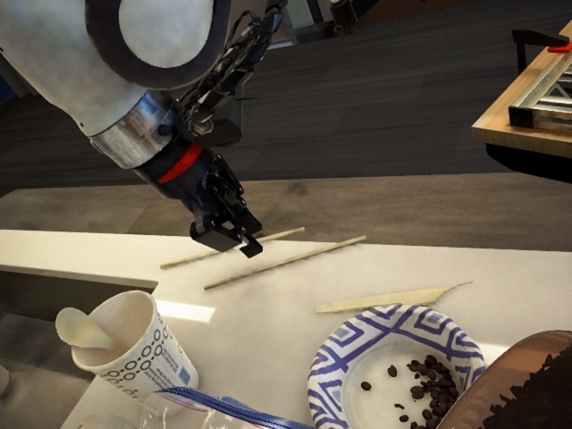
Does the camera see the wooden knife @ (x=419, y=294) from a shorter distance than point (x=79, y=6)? No.
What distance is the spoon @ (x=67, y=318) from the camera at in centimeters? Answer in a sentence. Judging by eye, the spoon @ (x=67, y=318) is 47.8cm from the camera.
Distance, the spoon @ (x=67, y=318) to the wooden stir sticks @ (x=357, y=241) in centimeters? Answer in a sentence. The wooden stir sticks @ (x=357, y=241) lie at a distance from the spoon @ (x=67, y=318) of about 32.5cm.
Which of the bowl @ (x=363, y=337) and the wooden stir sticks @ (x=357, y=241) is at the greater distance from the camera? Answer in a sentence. For the bowl @ (x=363, y=337) versus the wooden stir sticks @ (x=357, y=241), the deeper object is the wooden stir sticks.
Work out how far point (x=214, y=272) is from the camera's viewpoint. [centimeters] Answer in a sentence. Looking through the camera, point (x=214, y=272) is about 66.0cm away.
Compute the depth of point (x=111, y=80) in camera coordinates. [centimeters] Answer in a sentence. The camera is separated from point (x=111, y=80) by 43.7cm.
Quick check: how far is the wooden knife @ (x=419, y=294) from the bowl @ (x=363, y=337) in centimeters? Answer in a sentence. The estimated distance from the bowl @ (x=363, y=337) to the wooden knife @ (x=419, y=294) is 8.1cm.
